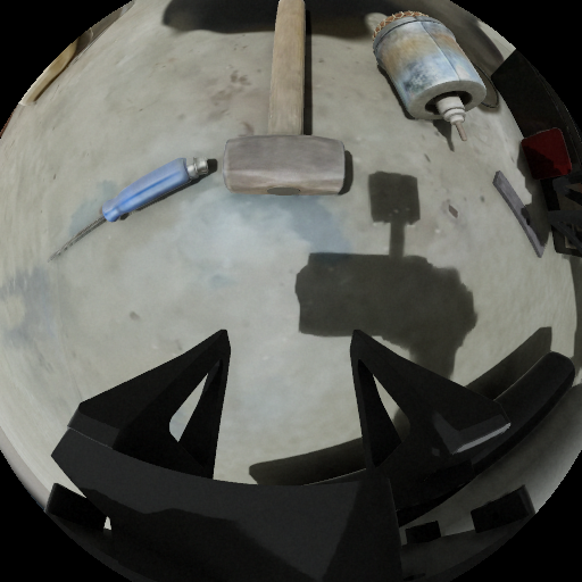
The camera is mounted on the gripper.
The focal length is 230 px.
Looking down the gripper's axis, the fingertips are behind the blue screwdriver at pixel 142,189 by ten centimetres.
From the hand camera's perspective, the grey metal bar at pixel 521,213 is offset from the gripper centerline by eight centimetres up.
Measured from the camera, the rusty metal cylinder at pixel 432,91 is eleven centimetres away.
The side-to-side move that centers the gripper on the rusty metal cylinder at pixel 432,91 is eleven centimetres to the right.
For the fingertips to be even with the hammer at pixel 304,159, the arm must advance eight centimetres.
